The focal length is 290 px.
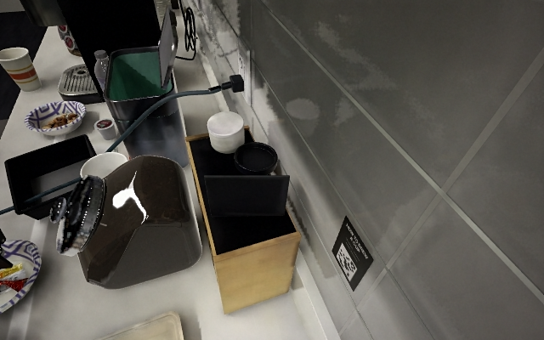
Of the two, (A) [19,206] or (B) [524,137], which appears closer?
(B) [524,137]

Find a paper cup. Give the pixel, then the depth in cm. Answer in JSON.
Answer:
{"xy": [13, 65], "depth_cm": 87.9}

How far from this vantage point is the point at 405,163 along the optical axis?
199 millimetres

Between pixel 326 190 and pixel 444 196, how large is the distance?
0.536 ft

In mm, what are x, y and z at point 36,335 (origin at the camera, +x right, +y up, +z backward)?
(-383, -269, -474)

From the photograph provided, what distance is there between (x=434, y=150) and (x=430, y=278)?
91 millimetres

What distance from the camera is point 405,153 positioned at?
197 mm

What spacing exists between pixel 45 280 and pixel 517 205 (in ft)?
2.265

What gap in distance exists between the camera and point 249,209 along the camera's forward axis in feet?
1.327

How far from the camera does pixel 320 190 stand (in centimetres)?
35.0

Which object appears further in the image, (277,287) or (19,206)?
(19,206)

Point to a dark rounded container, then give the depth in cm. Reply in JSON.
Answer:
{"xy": [160, 223], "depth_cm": 43.2}

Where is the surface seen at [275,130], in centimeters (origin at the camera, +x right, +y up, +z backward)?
(0.6, 6.3, -46.7)

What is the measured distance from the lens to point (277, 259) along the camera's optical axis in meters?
0.421

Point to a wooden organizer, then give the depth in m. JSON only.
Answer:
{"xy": [257, 275], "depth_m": 0.437}

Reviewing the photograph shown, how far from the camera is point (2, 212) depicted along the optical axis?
60.0 centimetres

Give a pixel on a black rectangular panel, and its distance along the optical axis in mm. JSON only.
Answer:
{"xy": [231, 201], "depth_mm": 390}

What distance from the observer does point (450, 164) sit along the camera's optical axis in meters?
0.165

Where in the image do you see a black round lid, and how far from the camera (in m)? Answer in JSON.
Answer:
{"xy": [265, 156], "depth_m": 0.499}

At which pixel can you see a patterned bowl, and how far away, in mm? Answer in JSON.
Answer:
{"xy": [58, 110], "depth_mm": 862}

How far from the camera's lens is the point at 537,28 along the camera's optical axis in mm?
113

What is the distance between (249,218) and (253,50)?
0.913 feet

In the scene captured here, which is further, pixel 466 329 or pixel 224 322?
pixel 224 322
